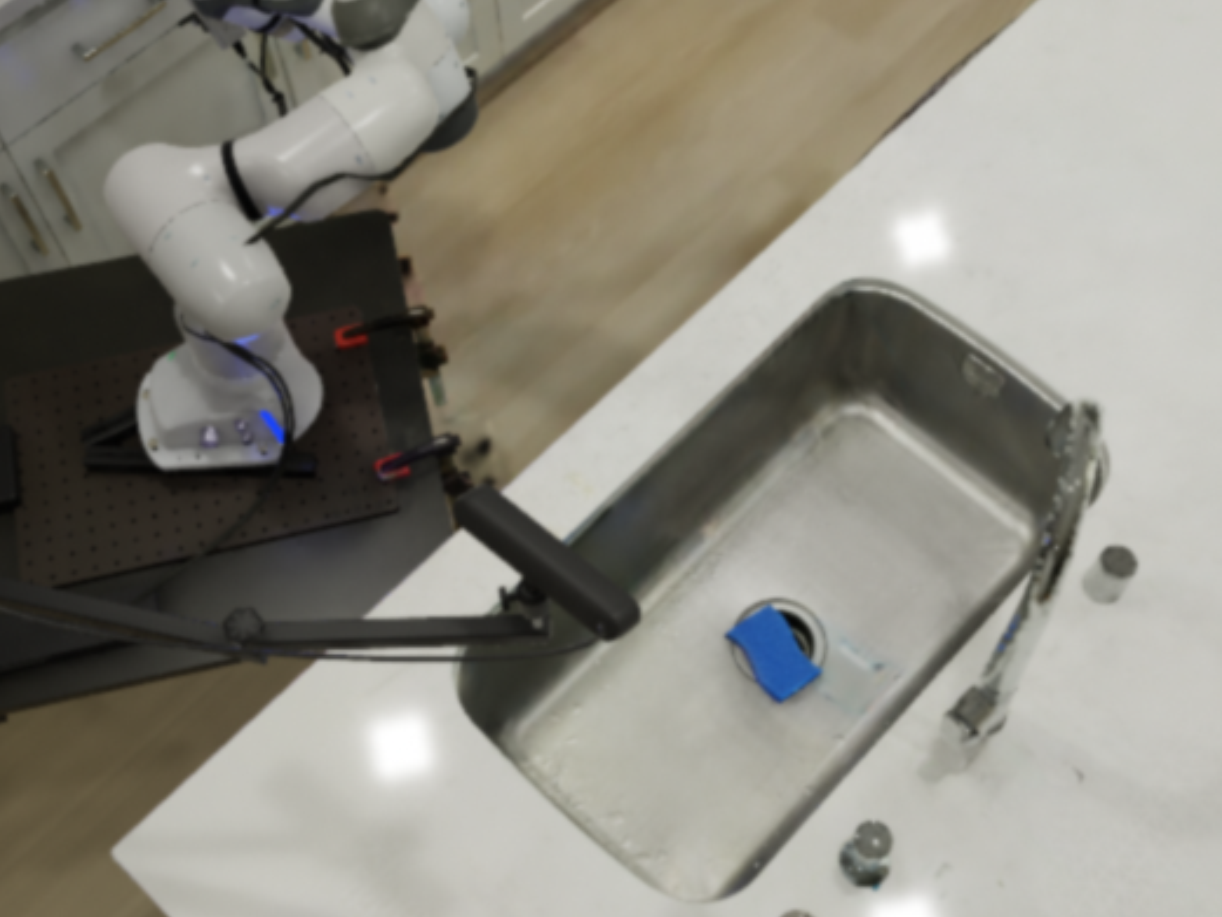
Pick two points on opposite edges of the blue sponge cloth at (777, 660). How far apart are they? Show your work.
Real span ~ 11.2 cm
Endpoints: (746, 618), (799, 689)
Span in the image = sqrt((799 - 746)**2 + (689 - 618)**2) = 89 px
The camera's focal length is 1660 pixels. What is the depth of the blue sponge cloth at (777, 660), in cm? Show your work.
Depth = focal length * real span / span in the image = 1660 * 11.2 / 89 = 208.9 cm
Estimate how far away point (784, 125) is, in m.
3.327
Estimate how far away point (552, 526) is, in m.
1.868
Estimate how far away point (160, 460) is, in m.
1.993
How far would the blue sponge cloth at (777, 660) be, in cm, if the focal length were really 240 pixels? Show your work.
Depth = focal length * real span / span in the image = 240 * 11.2 / 89 = 30.2 cm
